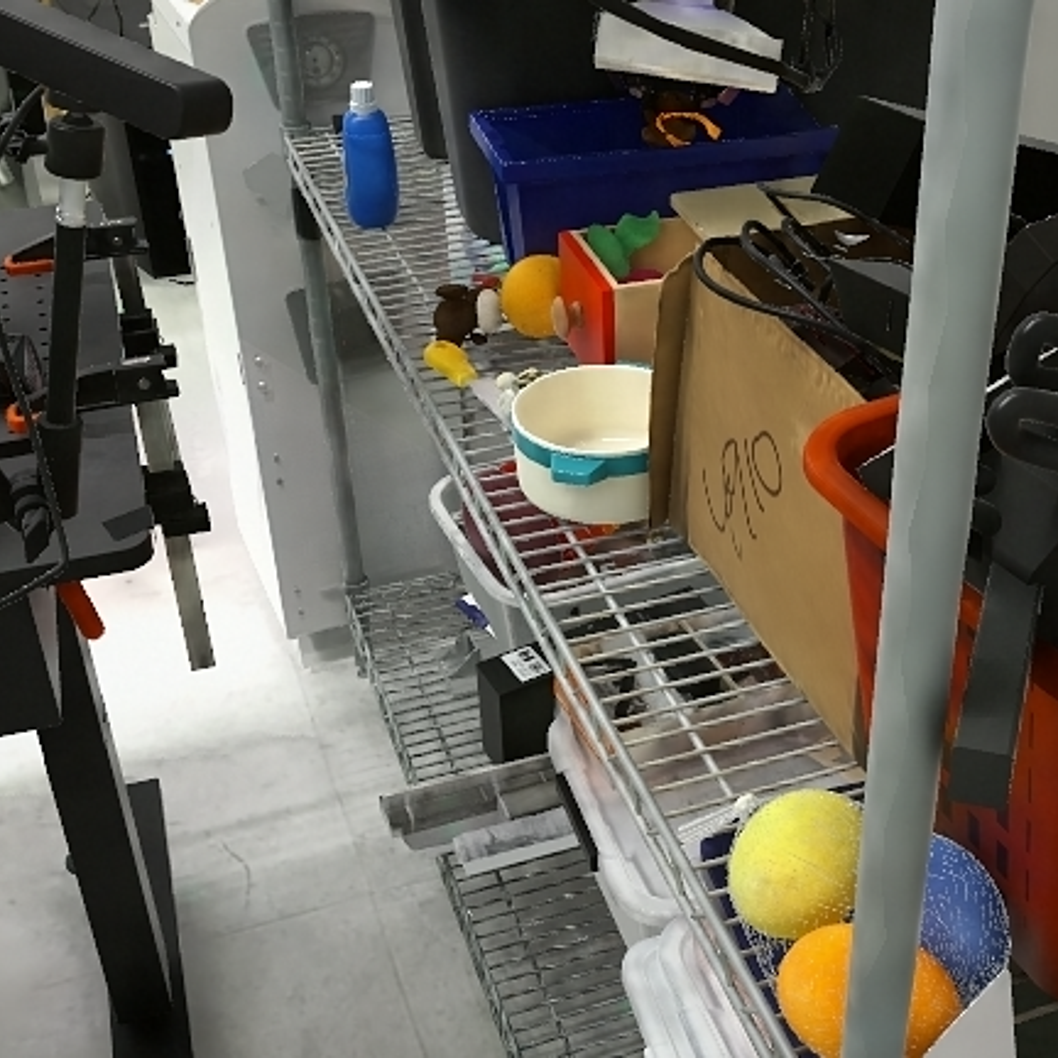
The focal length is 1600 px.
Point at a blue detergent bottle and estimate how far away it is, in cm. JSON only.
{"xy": [378, 177], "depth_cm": 145.2}
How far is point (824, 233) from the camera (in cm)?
95.8
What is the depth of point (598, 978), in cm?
168.3
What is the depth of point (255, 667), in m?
2.12
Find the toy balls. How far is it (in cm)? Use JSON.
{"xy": [794, 885], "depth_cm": 72.5}
